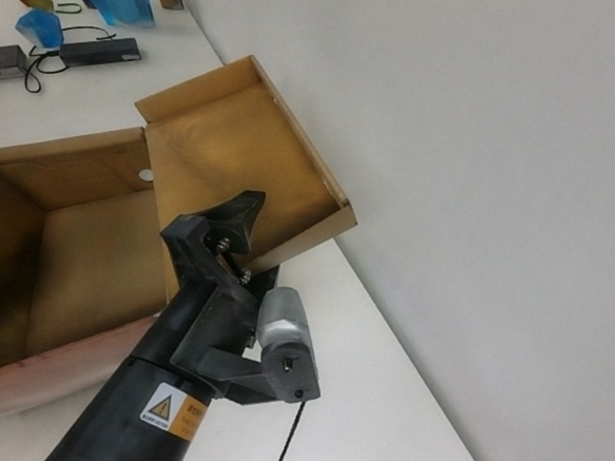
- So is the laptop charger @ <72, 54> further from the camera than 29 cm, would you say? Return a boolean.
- True
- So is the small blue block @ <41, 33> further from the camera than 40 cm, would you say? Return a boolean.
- True
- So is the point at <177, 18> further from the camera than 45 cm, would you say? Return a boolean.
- True
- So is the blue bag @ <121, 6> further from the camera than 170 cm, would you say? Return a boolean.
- False
